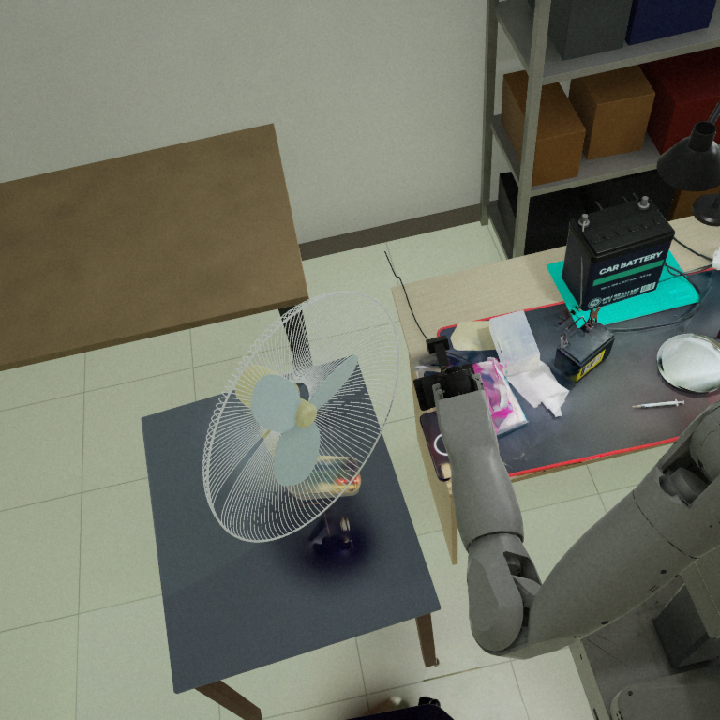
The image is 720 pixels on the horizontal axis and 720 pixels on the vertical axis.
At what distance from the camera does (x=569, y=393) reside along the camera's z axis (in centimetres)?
162.8

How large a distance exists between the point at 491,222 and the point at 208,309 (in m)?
1.368

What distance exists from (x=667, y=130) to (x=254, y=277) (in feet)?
4.530

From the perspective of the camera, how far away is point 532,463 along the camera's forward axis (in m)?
1.545

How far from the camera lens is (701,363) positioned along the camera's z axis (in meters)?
1.630

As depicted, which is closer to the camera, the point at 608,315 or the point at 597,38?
the point at 608,315

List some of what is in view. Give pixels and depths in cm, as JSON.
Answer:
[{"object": "small black battery", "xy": [593, 338], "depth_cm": 159.8}, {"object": "green cutting mat", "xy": [665, 298], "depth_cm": 173.7}, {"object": "electric fan", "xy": [276, 395], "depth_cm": 138.9}, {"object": "black car battery", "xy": [637, 262], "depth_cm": 164.3}, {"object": "round silver disc", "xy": [701, 374], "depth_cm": 161.5}, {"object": "translucent plastic box", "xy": [523, 358], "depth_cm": 163.8}]

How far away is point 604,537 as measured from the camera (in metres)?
0.959

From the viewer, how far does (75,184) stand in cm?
233.1

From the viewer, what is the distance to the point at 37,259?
2.162 meters

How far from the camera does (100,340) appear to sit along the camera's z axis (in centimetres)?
196.2

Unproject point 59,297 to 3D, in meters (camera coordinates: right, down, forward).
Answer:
(-0.846, -0.176, 2.066)

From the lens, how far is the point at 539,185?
7.803ft

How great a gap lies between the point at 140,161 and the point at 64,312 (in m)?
0.612

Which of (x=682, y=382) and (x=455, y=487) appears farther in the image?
(x=682, y=382)

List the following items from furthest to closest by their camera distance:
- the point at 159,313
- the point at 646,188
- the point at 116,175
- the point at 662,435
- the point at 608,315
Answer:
1. the point at 646,188
2. the point at 116,175
3. the point at 159,313
4. the point at 608,315
5. the point at 662,435

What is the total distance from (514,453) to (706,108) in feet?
4.597

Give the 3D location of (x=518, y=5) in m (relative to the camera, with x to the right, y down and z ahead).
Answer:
(0.482, -1.076, 2.225)
